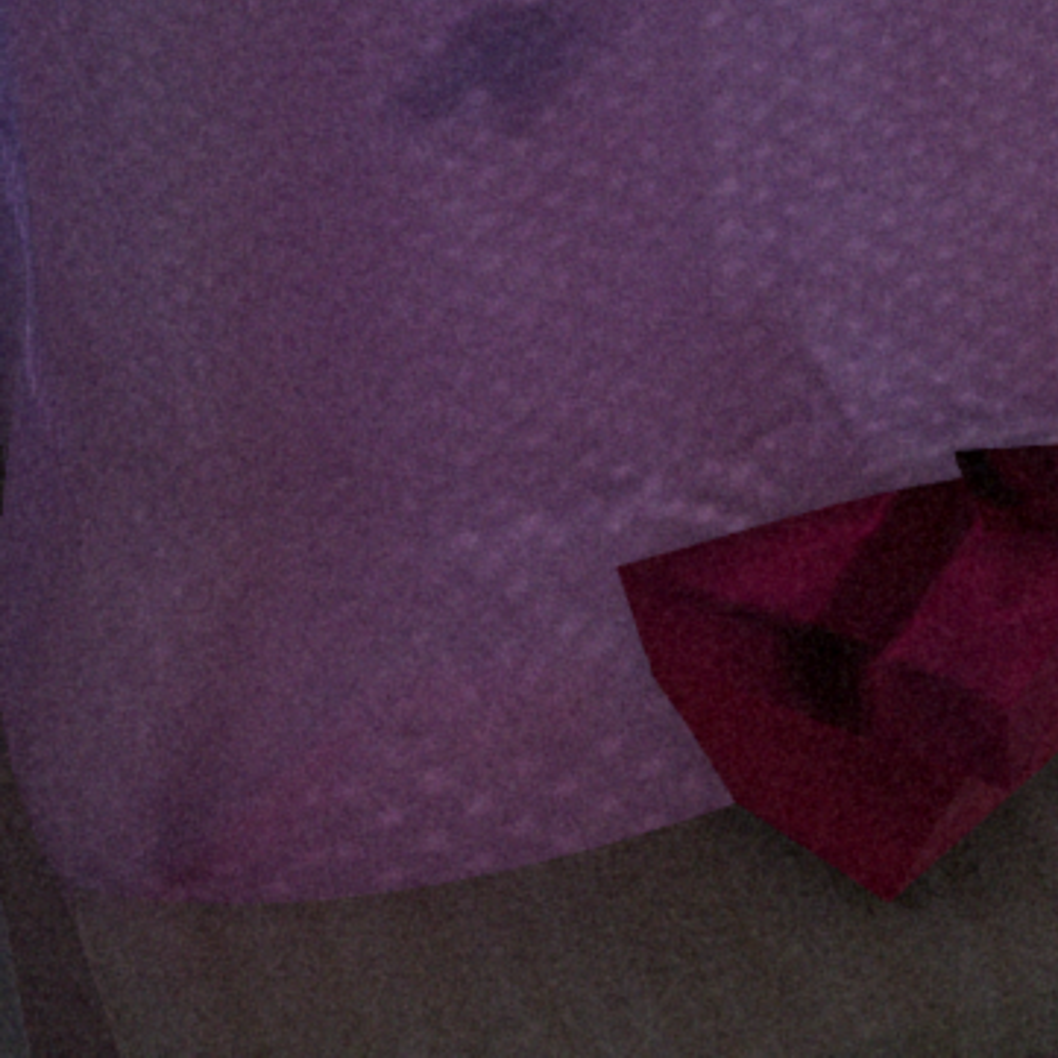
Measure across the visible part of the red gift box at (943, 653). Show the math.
Actual size ≈ 9.5 cm
Opposite edges: (889, 492), (995, 808)
Size in pixels = √((995 - 889)² + (808 - 492)²) = 333 px
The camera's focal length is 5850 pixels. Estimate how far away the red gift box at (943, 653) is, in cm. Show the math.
Distance from the camera = focal length · actual size / size in pixels = 5850 · 9.5 / 333 = 166.9 cm
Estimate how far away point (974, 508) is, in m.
1.575
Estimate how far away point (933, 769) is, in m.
1.553
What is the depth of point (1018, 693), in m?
1.527
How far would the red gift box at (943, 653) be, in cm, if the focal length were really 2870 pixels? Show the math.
Distance from the camera = focal length · actual size / size in pixels = 2870 · 9.5 / 333 = 81.9 cm
